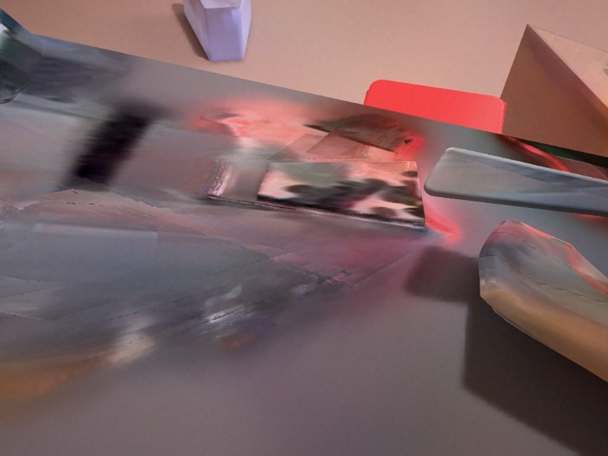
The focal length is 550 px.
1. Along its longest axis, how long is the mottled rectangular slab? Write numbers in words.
two hundred sixty-three millimetres
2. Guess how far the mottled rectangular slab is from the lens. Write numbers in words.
nine hundred thirty-eight millimetres
